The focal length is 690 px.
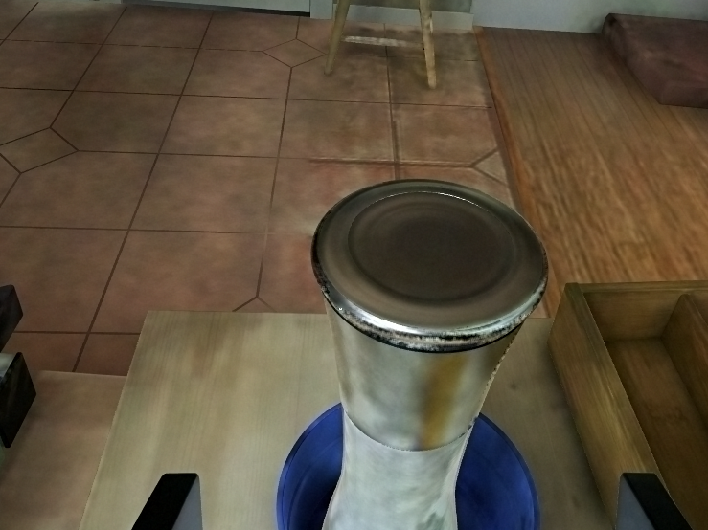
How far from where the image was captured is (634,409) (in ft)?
1.218

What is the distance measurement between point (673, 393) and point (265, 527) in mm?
228

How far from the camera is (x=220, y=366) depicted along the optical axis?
397 mm

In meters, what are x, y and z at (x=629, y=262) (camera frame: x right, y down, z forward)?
(0.750, -0.006, 1.855)

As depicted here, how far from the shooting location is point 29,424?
1.465 feet

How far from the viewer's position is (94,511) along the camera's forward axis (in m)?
0.334

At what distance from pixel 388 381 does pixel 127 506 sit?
0.205 m

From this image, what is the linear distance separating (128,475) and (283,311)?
133.8 centimetres

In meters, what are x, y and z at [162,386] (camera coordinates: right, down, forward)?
(-0.104, 0.066, 0.386)

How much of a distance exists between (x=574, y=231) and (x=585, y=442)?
167.5 centimetres

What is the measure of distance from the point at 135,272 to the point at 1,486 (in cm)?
139.9

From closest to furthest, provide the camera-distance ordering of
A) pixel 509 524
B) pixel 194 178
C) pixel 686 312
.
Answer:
pixel 509 524 < pixel 686 312 < pixel 194 178

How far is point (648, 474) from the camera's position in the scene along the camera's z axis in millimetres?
139

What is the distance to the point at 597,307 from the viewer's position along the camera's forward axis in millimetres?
386

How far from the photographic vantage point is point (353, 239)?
0.614 ft

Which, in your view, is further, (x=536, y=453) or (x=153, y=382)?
(x=153, y=382)

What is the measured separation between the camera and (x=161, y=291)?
1.721 metres

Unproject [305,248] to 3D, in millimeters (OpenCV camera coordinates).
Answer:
(-129, -45, 1854)

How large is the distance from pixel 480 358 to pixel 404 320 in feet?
0.084

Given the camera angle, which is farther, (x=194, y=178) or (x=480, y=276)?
(x=194, y=178)

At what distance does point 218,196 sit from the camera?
2004 millimetres

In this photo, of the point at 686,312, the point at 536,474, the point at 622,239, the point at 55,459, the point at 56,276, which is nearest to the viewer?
the point at 536,474

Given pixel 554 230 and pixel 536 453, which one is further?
pixel 554 230
